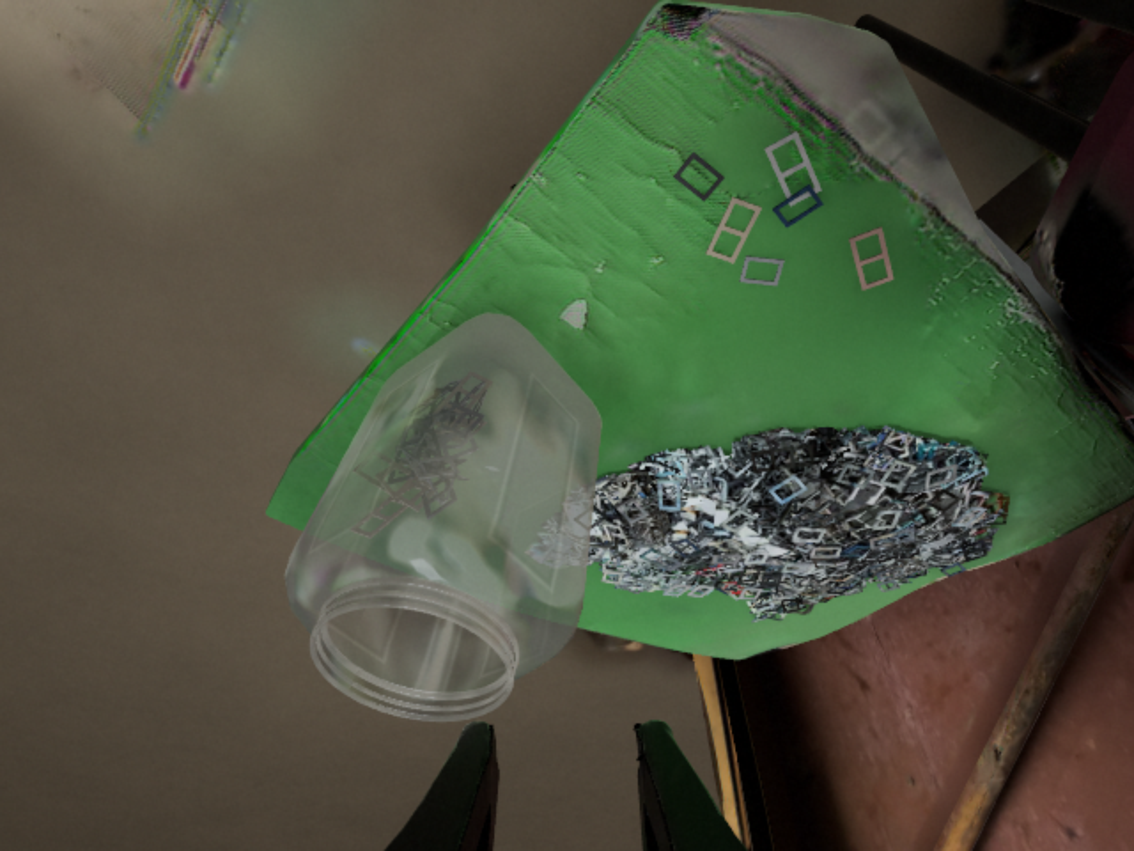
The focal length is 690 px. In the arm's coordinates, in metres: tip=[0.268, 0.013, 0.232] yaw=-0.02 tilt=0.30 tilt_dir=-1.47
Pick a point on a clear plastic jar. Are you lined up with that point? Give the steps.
Clear plastic jar: pixel (477, 562)
Where the gripper would land: (550, 192)
Offset right in the image ≈ -0.030 m
Offset up in the image ≈ -0.078 m
Image right, in the arm's axes = (cos(yaw), sin(yaw)) = (cos(-0.02), sin(-0.02)) = (1.000, -0.020)
Image up, in the arm's axes = (-sin(yaw), cos(yaw)) = (0.020, 1.000)
Move = offset right · image right + offset up · image up = -0.030 · (1.000, -0.020) + (-0.078) · (0.020, 1.000) = (-0.032, -0.077) m
Goal = tip + move = (0.268, 0.013) + (-0.032, -0.077) = (0.236, -0.064) m
Length of the move = √((-0.032)² + (-0.077)²) = 0.083 m
Lined up (within 0.02 m)? 0.083 ≥ 0.02, so no
